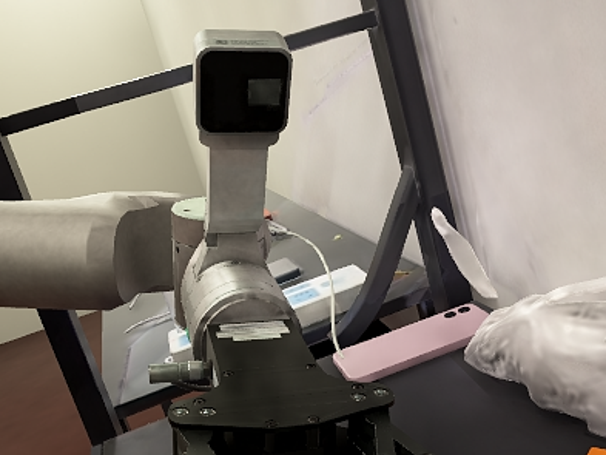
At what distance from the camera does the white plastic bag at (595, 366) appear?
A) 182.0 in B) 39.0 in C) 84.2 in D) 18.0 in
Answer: D)
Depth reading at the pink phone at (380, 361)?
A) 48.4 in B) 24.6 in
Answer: B)
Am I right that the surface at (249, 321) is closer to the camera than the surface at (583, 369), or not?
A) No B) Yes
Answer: B)
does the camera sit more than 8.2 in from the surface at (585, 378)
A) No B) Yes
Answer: B)
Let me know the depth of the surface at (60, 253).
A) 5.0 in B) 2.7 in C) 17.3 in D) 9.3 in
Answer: C)
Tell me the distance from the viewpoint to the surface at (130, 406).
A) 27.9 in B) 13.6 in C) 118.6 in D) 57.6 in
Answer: A)
